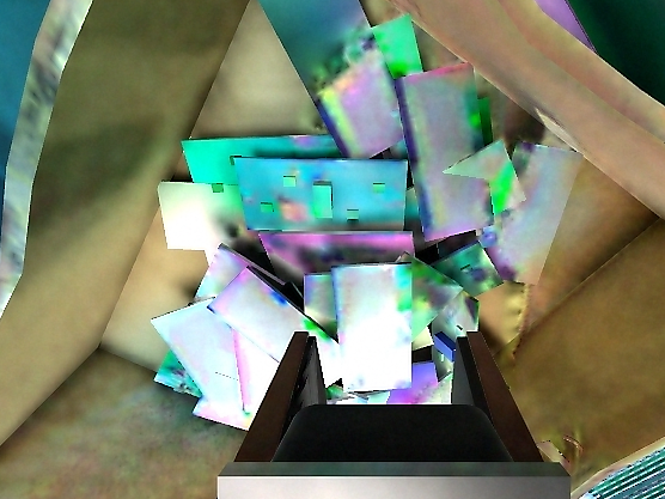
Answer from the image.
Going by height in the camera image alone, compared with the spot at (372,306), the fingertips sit lower.
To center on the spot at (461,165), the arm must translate right.
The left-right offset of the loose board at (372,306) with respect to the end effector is 0.5 cm to the left.
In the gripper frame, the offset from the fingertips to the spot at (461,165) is 2.6 cm to the right, 5.2 cm up and 4.5 cm forward.
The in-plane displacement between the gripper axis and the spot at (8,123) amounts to 13.8 cm to the left and 6.4 cm up.
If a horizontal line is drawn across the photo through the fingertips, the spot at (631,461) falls below it.
